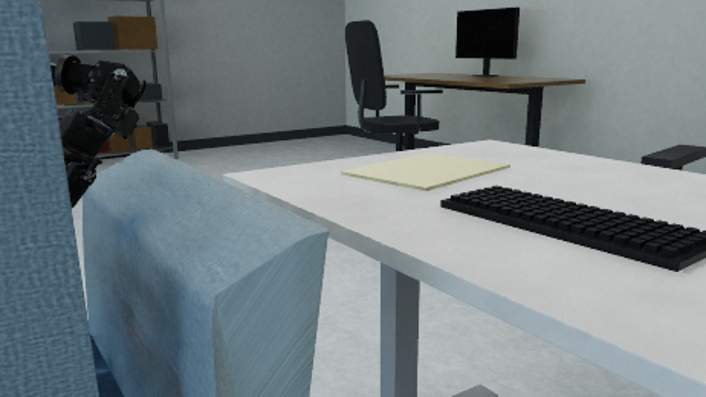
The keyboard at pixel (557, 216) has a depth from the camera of 32in.
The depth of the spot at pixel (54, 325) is 20in.
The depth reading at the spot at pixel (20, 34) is 17in.
